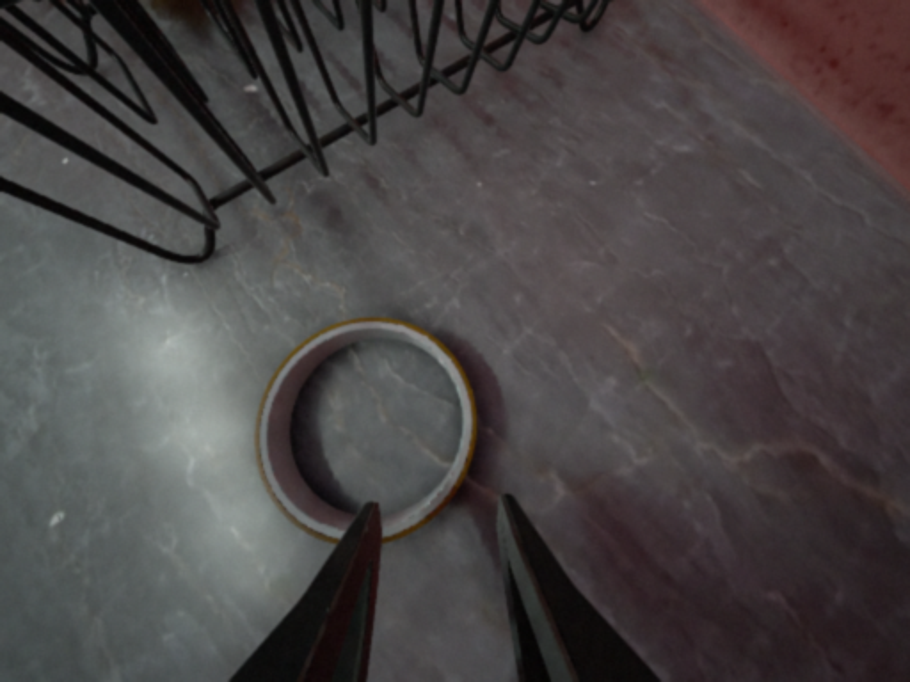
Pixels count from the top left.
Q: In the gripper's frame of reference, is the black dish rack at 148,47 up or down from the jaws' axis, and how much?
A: 4.5 in up
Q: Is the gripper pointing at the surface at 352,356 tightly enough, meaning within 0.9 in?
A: No
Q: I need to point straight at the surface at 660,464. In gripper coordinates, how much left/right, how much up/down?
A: 3.8 in right and 0.7 in down
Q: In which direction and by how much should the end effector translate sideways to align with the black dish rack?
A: 2.1 in left
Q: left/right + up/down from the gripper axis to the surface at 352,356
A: 1.6 in left and 0.9 in up
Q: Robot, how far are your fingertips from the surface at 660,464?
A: 4.0 in
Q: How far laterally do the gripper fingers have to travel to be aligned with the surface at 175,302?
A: 5.1 in left
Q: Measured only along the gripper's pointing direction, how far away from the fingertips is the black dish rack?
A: 0.6 in
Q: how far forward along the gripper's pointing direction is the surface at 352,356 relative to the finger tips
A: 2.7 in
